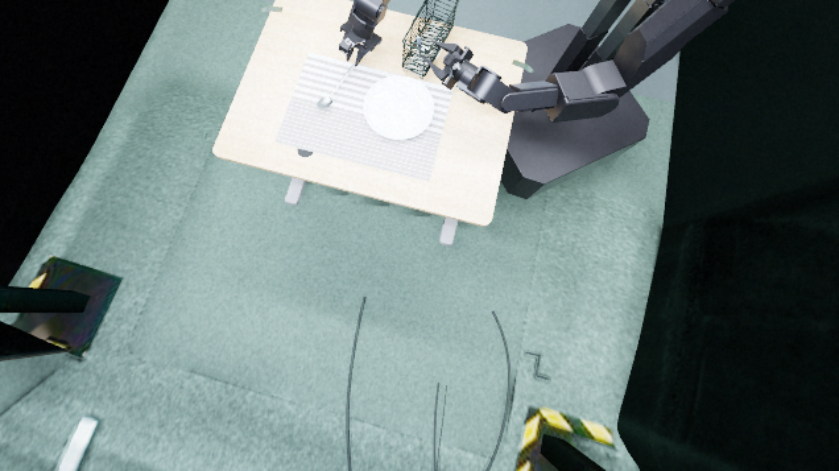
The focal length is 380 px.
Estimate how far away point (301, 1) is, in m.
1.193
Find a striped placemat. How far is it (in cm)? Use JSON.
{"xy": [333, 132], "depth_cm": 108.1}
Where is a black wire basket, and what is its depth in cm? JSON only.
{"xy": [412, 65], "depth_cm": 113.5}
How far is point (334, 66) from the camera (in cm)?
113.5
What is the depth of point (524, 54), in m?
1.164
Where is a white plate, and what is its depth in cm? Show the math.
Location: (397, 107)
Opposite edges: (364, 107), (434, 107)
Size in pixels = 434 - 364 = 70 px
Physical size ≈ 20.1 cm
Depth = focal length * physical size / size in pixels = 380 * 20.1 / 70 = 109.1 cm
